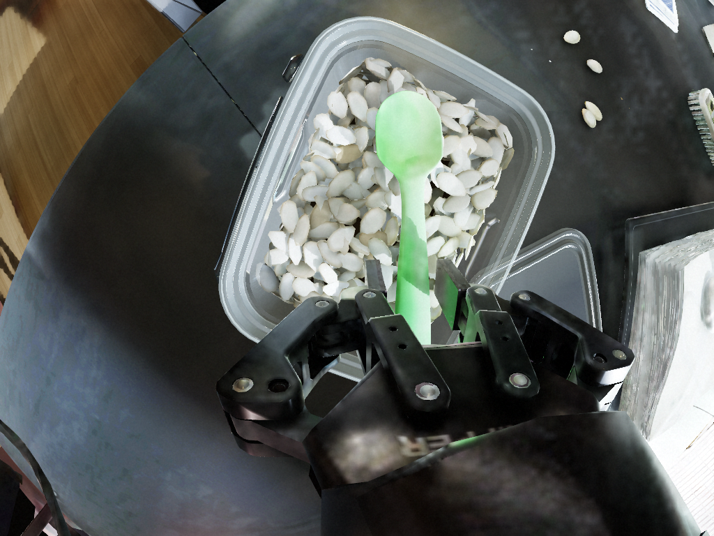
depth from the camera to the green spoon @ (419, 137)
around 158 mm
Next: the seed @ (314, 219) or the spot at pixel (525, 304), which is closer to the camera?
the spot at pixel (525, 304)
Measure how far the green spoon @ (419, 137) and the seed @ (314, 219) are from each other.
around 72 mm
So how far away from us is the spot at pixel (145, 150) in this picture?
around 201 mm
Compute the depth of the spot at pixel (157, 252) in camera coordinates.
around 220 mm
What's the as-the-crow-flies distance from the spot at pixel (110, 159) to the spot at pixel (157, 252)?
around 93 mm
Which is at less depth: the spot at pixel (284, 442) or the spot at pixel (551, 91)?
the spot at pixel (284, 442)
